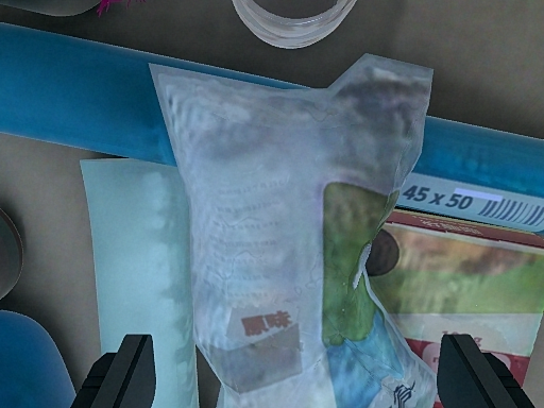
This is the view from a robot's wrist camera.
How far is pixel (419,376) from the white snack bag located at (316,219)?
0.090 metres
Tell me the distance from the viewpoint to pixel (419,376).
0.223 metres
what is distance of pixel (48,214) to the camera
0.260 metres
Need to know the nearer one: pixel (378,258) or pixel (309,176).
Pixel (309,176)
what is distance of the white snack bag located at (316,219) to the camera
0.193 metres
how far away is pixel (209,406) from pixel (443,63)
0.222 metres
does pixel (443,63) sit closer to the lens than pixel (209,406) does
Reply YES or NO.
YES
What depth would a depth sensor at the camera report for pixel (328,328)?
0.195 metres
